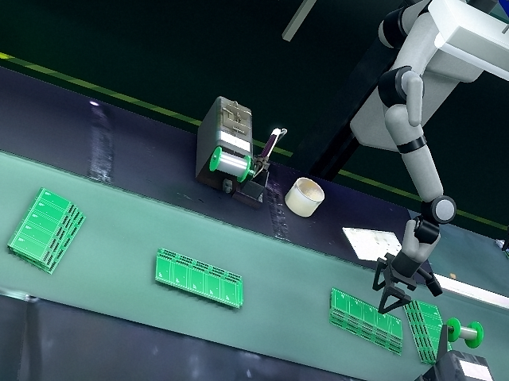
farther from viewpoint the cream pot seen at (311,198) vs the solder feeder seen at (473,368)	the cream pot
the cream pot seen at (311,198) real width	0.08m
